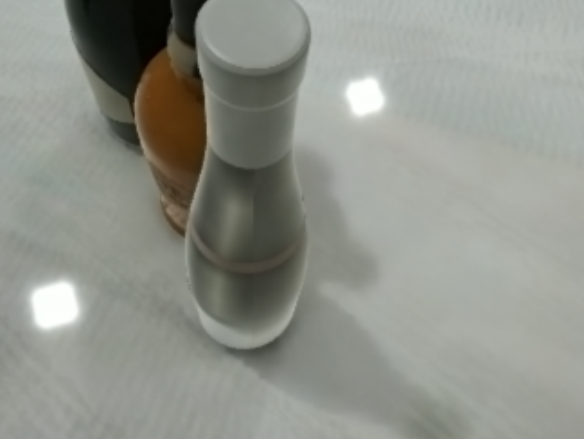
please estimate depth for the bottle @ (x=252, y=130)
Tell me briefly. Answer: Depth: 19.5 centimeters.
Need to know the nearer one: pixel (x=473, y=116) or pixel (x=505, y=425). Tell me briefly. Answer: I'd say pixel (x=505, y=425).
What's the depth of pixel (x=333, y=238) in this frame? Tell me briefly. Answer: The camera is 47.6 centimeters from pixel (x=333, y=238).
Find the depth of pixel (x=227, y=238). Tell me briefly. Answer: It's about 27.0 centimeters away.
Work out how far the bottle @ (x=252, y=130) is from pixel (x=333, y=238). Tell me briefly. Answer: ~28.8 centimeters
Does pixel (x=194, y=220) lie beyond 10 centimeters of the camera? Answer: yes
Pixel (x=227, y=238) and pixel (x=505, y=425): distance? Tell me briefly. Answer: ~27.3 centimeters
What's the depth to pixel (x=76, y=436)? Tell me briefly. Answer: Depth: 41.8 centimeters.
